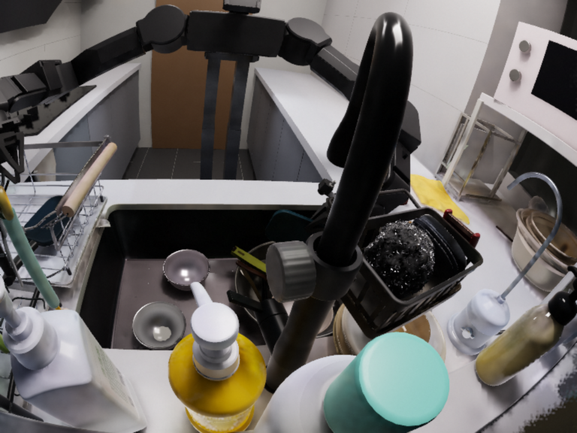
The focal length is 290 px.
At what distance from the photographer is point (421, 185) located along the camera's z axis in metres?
0.984

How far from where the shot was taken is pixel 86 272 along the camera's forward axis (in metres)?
0.441

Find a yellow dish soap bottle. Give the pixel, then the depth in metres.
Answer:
(229,400), 0.191 metres

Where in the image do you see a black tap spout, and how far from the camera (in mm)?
[373, 122], 153 mm

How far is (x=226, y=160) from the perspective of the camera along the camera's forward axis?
3.387ft

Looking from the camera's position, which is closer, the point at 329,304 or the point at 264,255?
the point at 329,304

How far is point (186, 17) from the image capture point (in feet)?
1.986

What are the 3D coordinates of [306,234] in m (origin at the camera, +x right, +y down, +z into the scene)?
(0.046, 0.045, 0.720)

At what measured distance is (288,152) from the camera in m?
1.401

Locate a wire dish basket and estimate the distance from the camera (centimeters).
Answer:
(66, 250), 43.9 centimeters

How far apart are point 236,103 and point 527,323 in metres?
0.956

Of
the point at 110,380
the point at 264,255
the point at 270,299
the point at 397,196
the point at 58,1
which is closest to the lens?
the point at 110,380

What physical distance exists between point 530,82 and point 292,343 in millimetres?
897

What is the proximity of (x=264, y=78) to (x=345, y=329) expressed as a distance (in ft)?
6.446

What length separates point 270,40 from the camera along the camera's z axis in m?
0.682

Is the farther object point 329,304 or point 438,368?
point 329,304

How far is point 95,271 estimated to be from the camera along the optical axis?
490 mm

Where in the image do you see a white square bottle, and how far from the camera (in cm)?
[110,404], 19.1 cm

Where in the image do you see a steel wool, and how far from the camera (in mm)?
(400, 249), 240 mm

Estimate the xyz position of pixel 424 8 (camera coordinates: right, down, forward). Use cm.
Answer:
(65.0, -99.5, 101.1)

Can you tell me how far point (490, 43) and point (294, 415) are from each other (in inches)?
47.91

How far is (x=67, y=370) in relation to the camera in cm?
14.8
